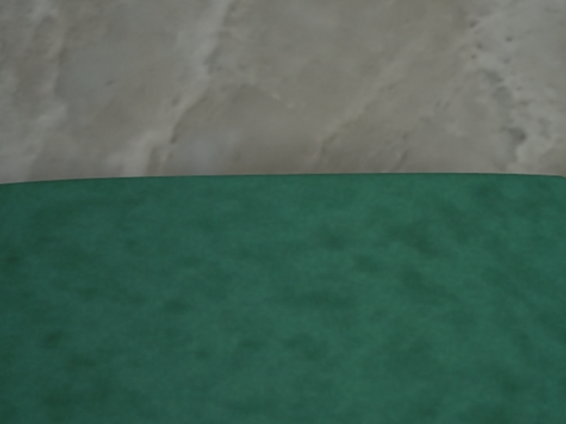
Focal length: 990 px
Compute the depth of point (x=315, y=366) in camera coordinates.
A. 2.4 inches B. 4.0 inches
B

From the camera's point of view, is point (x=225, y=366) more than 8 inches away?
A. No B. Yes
A

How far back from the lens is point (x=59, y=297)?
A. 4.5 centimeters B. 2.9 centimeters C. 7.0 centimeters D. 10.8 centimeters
D

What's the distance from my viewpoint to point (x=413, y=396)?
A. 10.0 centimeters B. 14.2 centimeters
A

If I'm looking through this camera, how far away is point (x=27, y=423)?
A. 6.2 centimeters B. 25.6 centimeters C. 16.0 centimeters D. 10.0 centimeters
D

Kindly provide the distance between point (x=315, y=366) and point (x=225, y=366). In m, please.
0.009 meters

